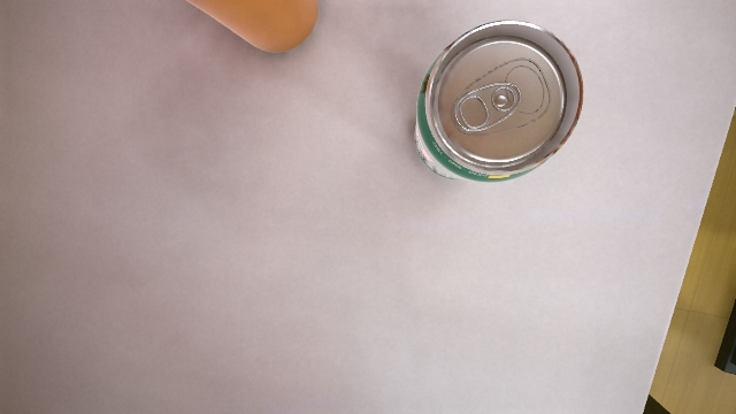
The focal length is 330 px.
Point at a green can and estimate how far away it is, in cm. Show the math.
Pixel: (523, 79)
Edge pixels: (418, 95), (581, 107)
Apparent span = sqrt((581 - 418)**2 + (107 - 95)**2) = 163 px
Real span ~ 5.3 cm
Depth = focal length * real span / apparent span = 330 * 5.3 / 163 = 10.7 cm
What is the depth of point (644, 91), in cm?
19.4
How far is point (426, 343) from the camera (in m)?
0.22
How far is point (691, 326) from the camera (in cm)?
89.0
